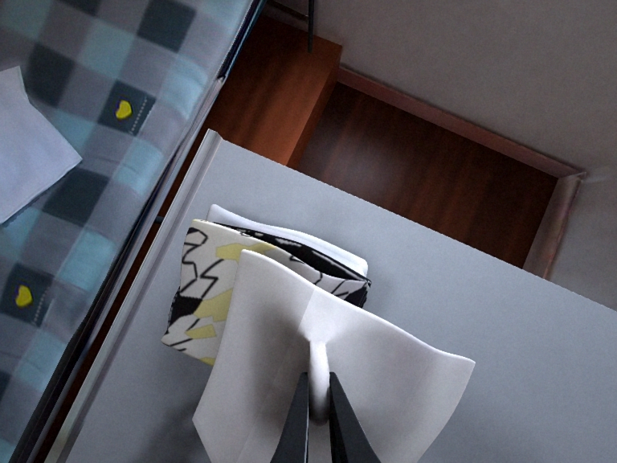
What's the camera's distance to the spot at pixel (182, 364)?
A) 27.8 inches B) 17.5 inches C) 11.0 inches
C
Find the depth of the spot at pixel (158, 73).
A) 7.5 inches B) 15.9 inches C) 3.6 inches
B
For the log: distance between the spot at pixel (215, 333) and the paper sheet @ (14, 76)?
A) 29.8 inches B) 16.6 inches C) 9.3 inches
A
